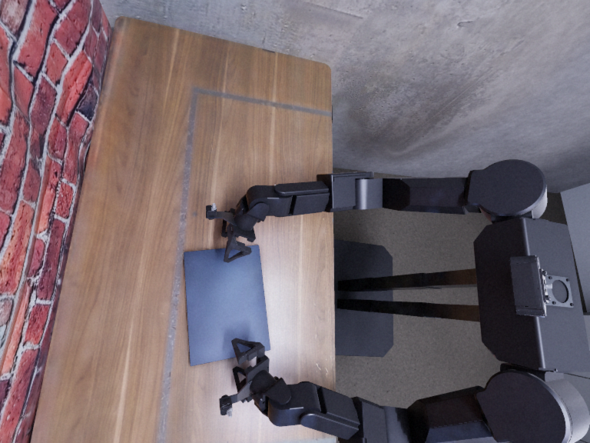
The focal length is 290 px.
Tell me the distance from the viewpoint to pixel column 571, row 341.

Approximately 50.0 cm

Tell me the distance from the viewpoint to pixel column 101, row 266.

Approximately 76.8 cm

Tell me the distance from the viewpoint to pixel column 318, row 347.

Approximately 87.0 cm

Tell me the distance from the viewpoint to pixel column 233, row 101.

Approximately 98.5 cm

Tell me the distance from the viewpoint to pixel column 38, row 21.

Approximately 61.9 cm

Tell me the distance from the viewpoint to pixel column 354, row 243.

Approximately 167.5 cm

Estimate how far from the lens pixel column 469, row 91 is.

Approximately 132.0 cm

